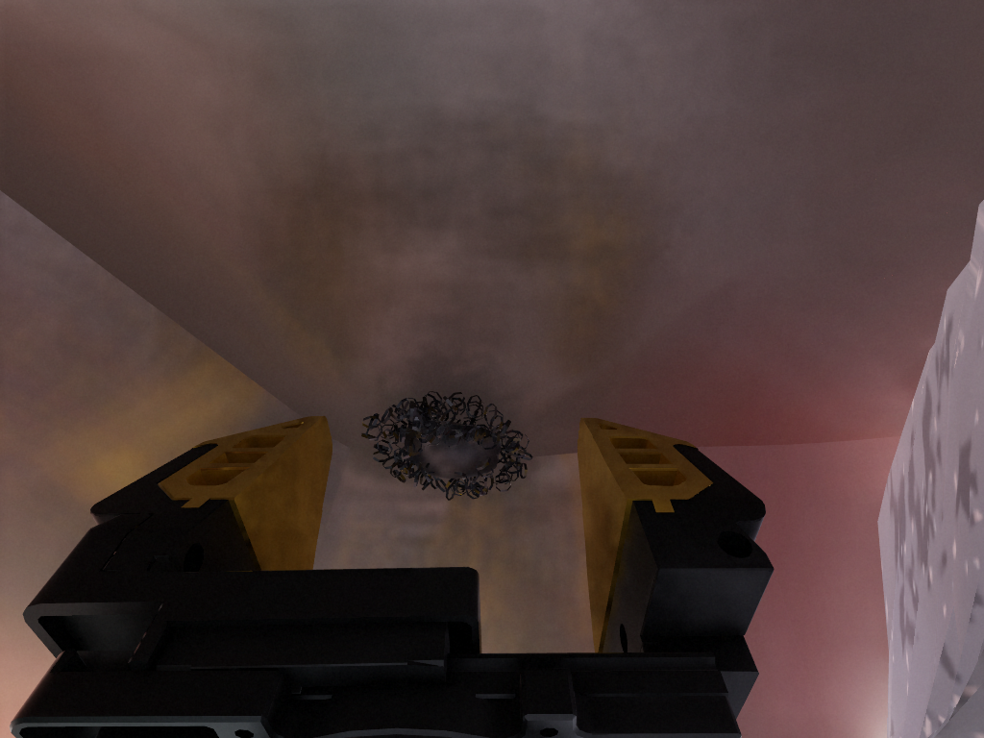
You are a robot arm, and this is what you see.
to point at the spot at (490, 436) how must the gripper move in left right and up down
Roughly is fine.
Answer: Right: 1 centimeter / down: 0 centimeters.
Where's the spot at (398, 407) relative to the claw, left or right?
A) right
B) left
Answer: B
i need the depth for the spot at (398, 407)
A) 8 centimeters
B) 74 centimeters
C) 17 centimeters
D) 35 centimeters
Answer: C
